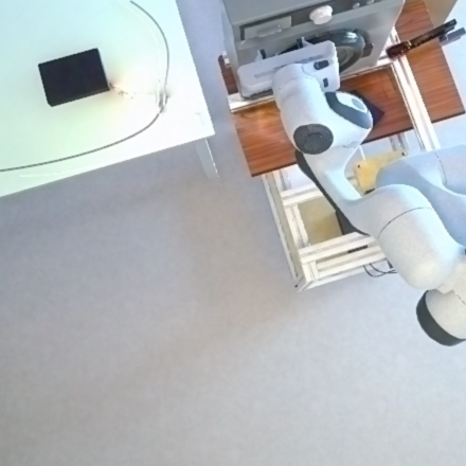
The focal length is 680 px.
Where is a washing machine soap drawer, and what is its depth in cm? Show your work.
Location: (262, 31)
Edges: (244, 35), (291, 21)
Size in pixels = sqrt((291 - 244)^2 + (35 - 21)^2) = 49 px
Physical size: about 10.1 cm
Distance from the camera = focal length * physical size / size in pixels = 680 * 10.1 / 49 = 140.2 cm
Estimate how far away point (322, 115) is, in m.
1.207
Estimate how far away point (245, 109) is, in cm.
184.4
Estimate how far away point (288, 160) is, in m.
1.819
